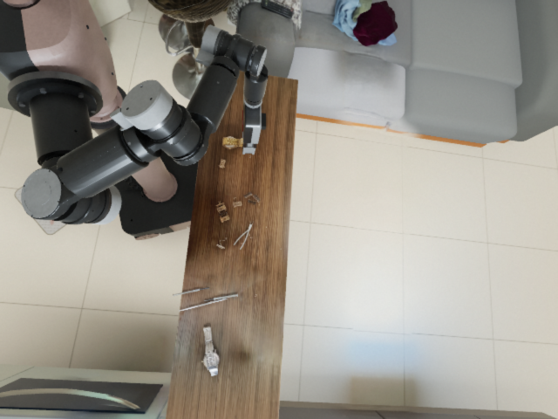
Query: How much farther into the scene does the dark ridged bar at (286, 15) lie than the silver wristwatch at (214, 357)?
(a) 353mm (b) 793mm (c) 529mm (d) 236mm
Result: (b)
Query: Depth reading at the oven door at (63, 401)?
(a) 1200mm (b) 2536mm
Result: (a)
Query: I'd like to know the distance between the silver wristwatch at (214, 357) and the oven door at (63, 401).
(a) 716mm (b) 402mm (c) 1275mm
Result: (a)
Query: Which one is farther, camera-wise: the surface at (186, 191) or the surface at (8, 70)?
(a) the surface at (186, 191) (b) the surface at (8, 70)
Result: (a)
Query: Say the depth of the surface at (131, 133).
(a) 919mm (b) 2872mm (c) 1624mm (d) 520mm
Result: (d)
Query: I'd like to know which is nearer the camera: the surface at (249, 122) or the surface at (138, 166).
(a) the surface at (138, 166) (b) the surface at (249, 122)
Result: (a)
Query: What's the depth to the surface at (68, 150)?
(a) 2246mm (b) 4253mm (c) 1186mm (d) 626mm
Result: (d)
